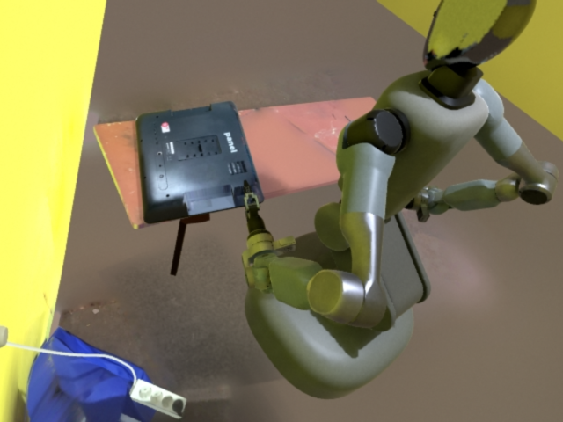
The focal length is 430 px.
Question: How far does the white power strip at (x=149, y=398) sit from point (x=483, y=93)?
(A) 186 centimeters
(B) 273 centimeters
(C) 127 centimeters
(D) 87 centimeters
Answer: (C)

Question: Say the depth of the black monitor at (x=206, y=171).
(A) 128 centimeters
(B) 19 centimeters
(C) 36 centimeters
(D) 68 centimeters
Answer: (A)

Question: is point (x=97, y=406) more distant from the lens than point (x=462, y=38)
(A) No
(B) Yes
Answer: (B)

Question: Camera distance of the white power strip at (x=149, y=398)?
(A) 239 centimeters
(B) 128 centimeters
Answer: (B)

Question: Could you check which is nearer to the camera, point (x=283, y=374) or point (x=483, y=93)?
(A) point (x=283, y=374)
(B) point (x=483, y=93)
Answer: (B)

Question: What distance separates point (x=487, y=47) from the camera?
(A) 84 centimeters
(B) 558 centimeters
(C) 158 centimeters
(D) 297 centimeters
Answer: (A)

Question: Camera distance of point (x=345, y=283)?
(A) 75 centimeters
(B) 41 centimeters
(C) 23 centimeters
Answer: (A)

